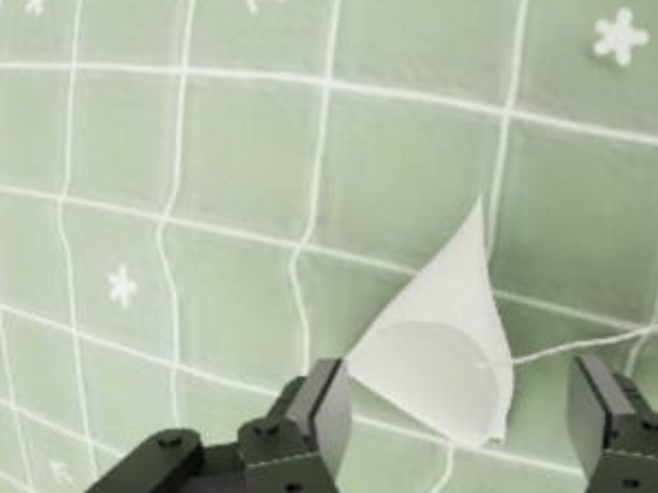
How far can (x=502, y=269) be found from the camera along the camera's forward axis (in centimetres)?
15.8

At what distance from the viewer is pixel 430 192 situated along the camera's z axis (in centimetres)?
16.2

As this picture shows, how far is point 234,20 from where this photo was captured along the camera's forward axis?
0.176 m

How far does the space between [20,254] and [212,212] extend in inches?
3.94

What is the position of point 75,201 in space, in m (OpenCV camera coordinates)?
(-0.093, -0.018, 0.213)

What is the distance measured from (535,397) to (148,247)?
13.3cm

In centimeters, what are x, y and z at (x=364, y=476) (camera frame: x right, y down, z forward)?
(1.0, 7.4, 18.8)

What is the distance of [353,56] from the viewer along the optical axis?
0.537 feet

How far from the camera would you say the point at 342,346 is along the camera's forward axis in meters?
0.181

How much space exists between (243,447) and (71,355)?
0.497 feet

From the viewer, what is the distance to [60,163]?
0.701 feet

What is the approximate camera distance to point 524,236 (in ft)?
0.506

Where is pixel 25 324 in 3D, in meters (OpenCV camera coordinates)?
(-0.130, 0.029, 0.239)

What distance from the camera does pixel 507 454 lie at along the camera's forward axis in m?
0.167

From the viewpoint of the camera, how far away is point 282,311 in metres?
0.187

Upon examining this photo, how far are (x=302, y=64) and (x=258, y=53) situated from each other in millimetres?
15
